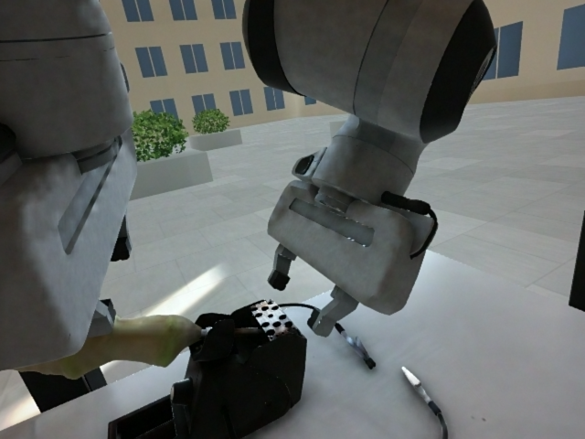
In the depth comparison of the spot at pixel (412, 4) and the spot at pixel (521, 386), the closer one is the spot at pixel (412, 4).
The spot at pixel (48, 325) has a depth from the camera of 126mm.
The spot at pixel (51, 72) is at a depth of 134mm.
